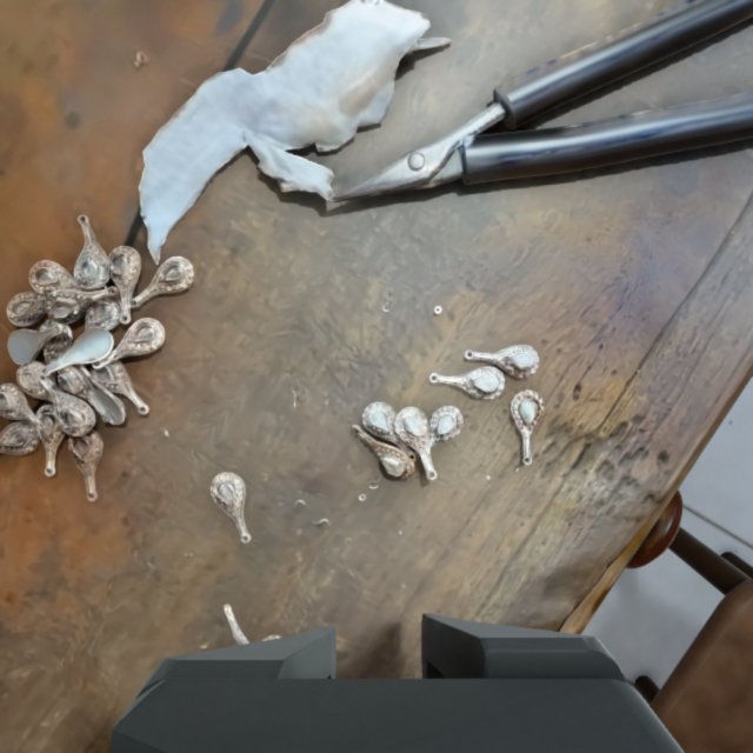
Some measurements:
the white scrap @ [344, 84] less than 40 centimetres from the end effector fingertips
Yes.
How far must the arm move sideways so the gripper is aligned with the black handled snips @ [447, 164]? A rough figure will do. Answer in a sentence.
That's 2 centimetres to the right.
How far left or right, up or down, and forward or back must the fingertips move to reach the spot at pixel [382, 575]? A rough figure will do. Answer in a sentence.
That's 0 centimetres to the right, 1 centimetre up and 3 centimetres forward.
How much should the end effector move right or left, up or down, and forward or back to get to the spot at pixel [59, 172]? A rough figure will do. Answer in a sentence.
The spot at pixel [59, 172] is 10 centimetres to the left, 13 centimetres up and 3 centimetres forward.
